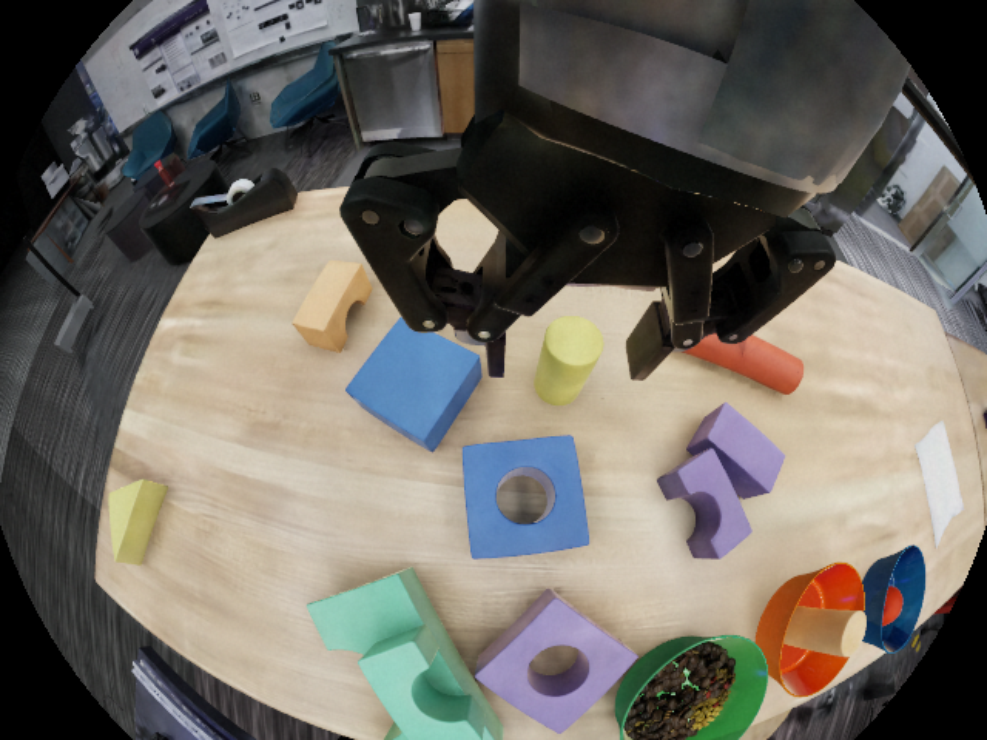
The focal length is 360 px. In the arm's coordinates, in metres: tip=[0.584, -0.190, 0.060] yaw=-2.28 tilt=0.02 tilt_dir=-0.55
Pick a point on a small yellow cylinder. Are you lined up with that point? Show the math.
Small yellow cylinder: pixel (557, 373)
Where the gripper would land: (540, 430)
Gap right in the picture: about 0.005 m
Gap up in the picture: about 0.022 m
Picture right, in the arm's axes = (cos(yaw), sin(yaw)) = (cos(-2.28), sin(-2.28)) = (-0.651, -0.759)
Picture up, in the arm's axes = (-sin(yaw), cos(yaw)) = (0.759, -0.651)
Move = gap right * picture right + gap up * picture up = 0.005 * (-0.651, -0.759) + 0.022 * (0.759, -0.651) = (0.013, -0.018) m
New position = tip + move = (0.584, -0.190) + (0.013, -0.018) = (0.597, -0.208) m
Length of the move = sqrt(0.013^2 + (-0.018)^2) = 0.022 m
Lined up (within 0.02 m)? 0.022 >= 0.02, so no
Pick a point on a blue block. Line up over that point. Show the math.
Blue block: pixel (481, 475)
Where the gripper would land: (540, 430)
Gap right in the picture: about -0.042 m
Gap up in the picture: about -0.043 m
Picture right, in the arm's axes = (cos(yaw), sin(yaw)) = (cos(-2.28), sin(-2.28)) = (-0.651, -0.759)
Picture up, in the arm's axes = (-sin(yaw), cos(yaw)) = (0.759, -0.651)
Move = gap right * picture right + gap up * picture up = -0.042 * (-0.651, -0.759) + (-0.043) * (0.759, -0.651) = (-0.005, 0.060) m
New position = tip + move = (0.584, -0.190) + (-0.005, 0.060) = (0.579, -0.130) m
Length of the move = sqrt((-0.005)^2 + 0.060^2) = 0.060 m
Lined up already (within 0.02 m)? 0.060 >= 0.02, so no
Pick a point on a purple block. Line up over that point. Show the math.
Purple block: pixel (588, 669)
Where the gripper would land: (540, 430)
Gap right in the picture: about 0.029 m
Gap up in the picture: about -0.175 m
Picture right, in the arm's axes = (cos(yaw), sin(yaw)) = (cos(-2.28), sin(-2.28)) = (-0.651, -0.759)
Picture up, in the arm's axes = (-sin(yaw), cos(yaw)) = (0.759, -0.651)
Move = gap right * picture right + gap up * picture up = 0.029 * (-0.651, -0.759) + (-0.175) * (0.759, -0.651) = (-0.152, 0.092) m
New position = tip + move = (0.584, -0.190) + (-0.152, 0.092) = (0.432, -0.098) m
Length of the move = sqrt((-0.152)^2 + 0.092^2) = 0.178 m
Lined up already (within 0.02 m)? 0.178 >= 0.02, so no
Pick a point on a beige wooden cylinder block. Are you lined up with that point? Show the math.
Beige wooden cylinder block: pixel (804, 618)
Where the gripper would land: (540, 430)
Gap right in the picture: about 0.228 m
Gap up in the picture: about -0.186 m
Picture right, in the arm's axes = (cos(yaw), sin(yaw)) = (cos(-2.28), sin(-2.28)) = (-0.651, -0.759)
Picture up, in the arm's axes = (-sin(yaw), cos(yaw)) = (0.759, -0.651)
Move = gap right * picture right + gap up * picture up = 0.228 * (-0.651, -0.759) + (-0.186) * (0.759, -0.651) = (-0.290, -0.052) m
New position = tip + move = (0.584, -0.190) + (-0.290, -0.052) = (0.294, -0.242) m
Length of the move = sqrt((-0.290)^2 + (-0.052)^2) = 0.295 m
Lined up (within 0.02 m)? 0.295 >= 0.02, so no
